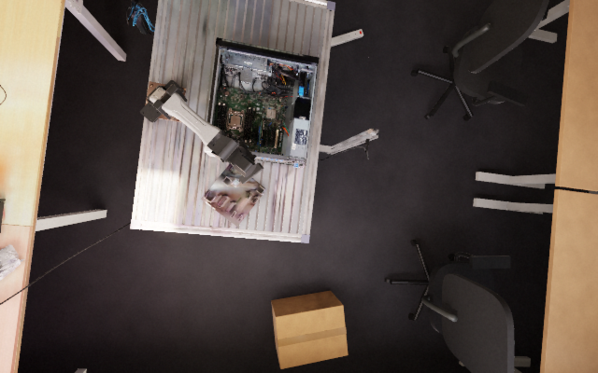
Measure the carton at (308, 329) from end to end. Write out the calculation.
Physical size ≈ 46.8 cm
Edge pixels: (274, 335), (344, 323)
Apparent size = sqrt((344 - 274)^2 + (335 - 323)^2) = 71 px
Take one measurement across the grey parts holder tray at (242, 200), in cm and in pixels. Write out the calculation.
Physical size ≈ 21.0 cm
Edge pixels: (215, 180), (252, 208)
Apparent size = sqrt((252 - 215)^2 + (208 - 180)^2) = 46 px
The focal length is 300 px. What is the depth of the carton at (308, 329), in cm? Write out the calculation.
Distance from the camera = focal length * physical size / apparent size = 300 * 46.8 / 71 = 197.7 cm
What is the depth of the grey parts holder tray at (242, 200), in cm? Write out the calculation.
Distance from the camera = focal length * physical size / apparent size = 300 * 21.0 / 46 = 137.0 cm
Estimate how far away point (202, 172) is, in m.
1.349
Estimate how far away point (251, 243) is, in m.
2.182
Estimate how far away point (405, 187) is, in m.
2.417
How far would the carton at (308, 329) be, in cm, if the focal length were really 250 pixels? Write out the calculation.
Distance from the camera = focal length * physical size / apparent size = 250 * 46.8 / 71 = 164.8 cm
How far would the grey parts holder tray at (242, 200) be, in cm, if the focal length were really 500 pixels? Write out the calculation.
Distance from the camera = focal length * physical size / apparent size = 500 * 21.0 / 46 = 228.3 cm
